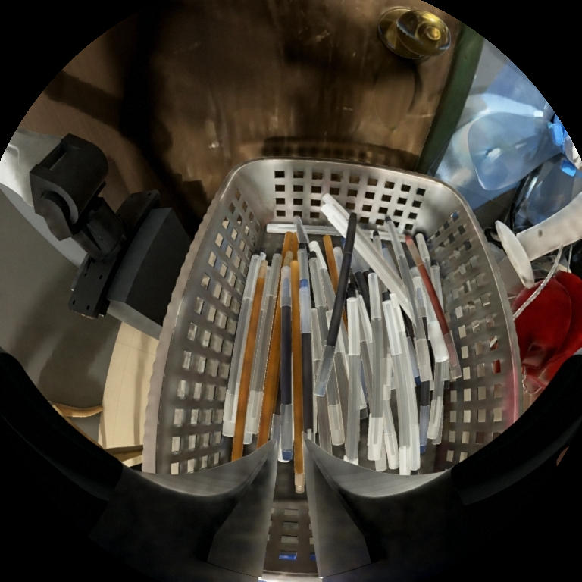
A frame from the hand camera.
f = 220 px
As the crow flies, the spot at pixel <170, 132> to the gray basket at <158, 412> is 34.7 centimeters.
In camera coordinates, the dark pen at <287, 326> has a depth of 15.1 centimeters.
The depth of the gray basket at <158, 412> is 8.1 centimeters.
